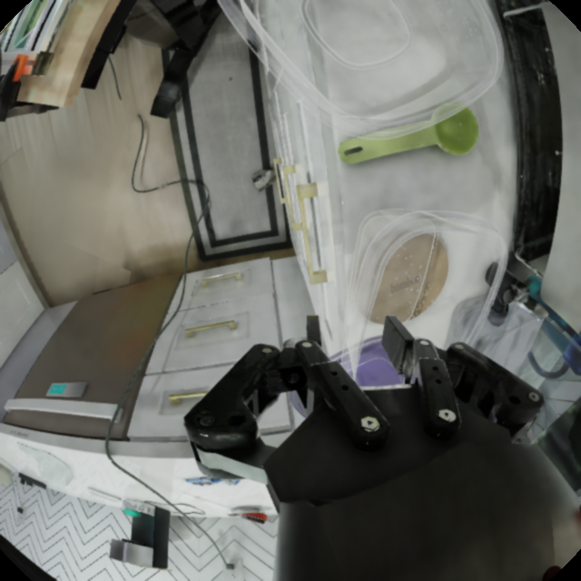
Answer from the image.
Which is further into the scene, the spot at [207, 86] or the spot at [238, 441]?
=> spot at [207, 86]
Which is further into the scene, the drawer at [242, 286] or the spot at [74, 258]?
=> spot at [74, 258]
Which is further into the scene, the black grey angular stand at [139, 550] or the spot at [119, 121]?
=> spot at [119, 121]
Which is further into the scene, the spot at [113, 470] or the spot at [46, 292]?
=> spot at [46, 292]
I need to know: is the spot at [72, 468] over 0.2 meters from the camera? True or false?
=> true
Calculate the distance from the black grey angular stand at [139, 550] to the drawer at [242, 286]. Report lengths in metres. Leave out the unit.
=> 1.016
